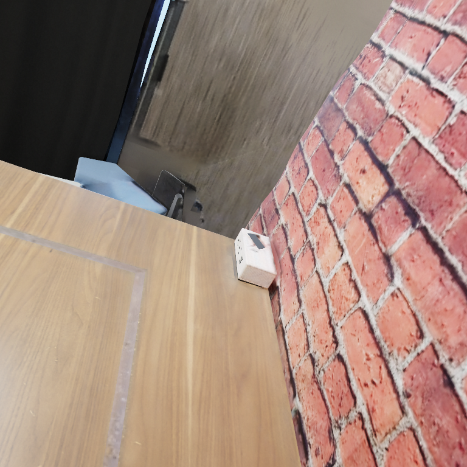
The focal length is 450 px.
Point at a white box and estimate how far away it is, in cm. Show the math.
Pixel: (255, 252)
Opposite edges: (235, 259), (273, 256)
Span in pixels = √((273 − 235)² + (259 − 256)²) = 38 px
Real span ≈ 8.1 cm
Distance from the camera = focal length × real span ÷ span in pixels = 450 × 8.1 ÷ 38 = 95.9 cm
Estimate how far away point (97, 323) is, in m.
0.700
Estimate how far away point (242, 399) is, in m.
0.698
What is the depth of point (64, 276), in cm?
74.9
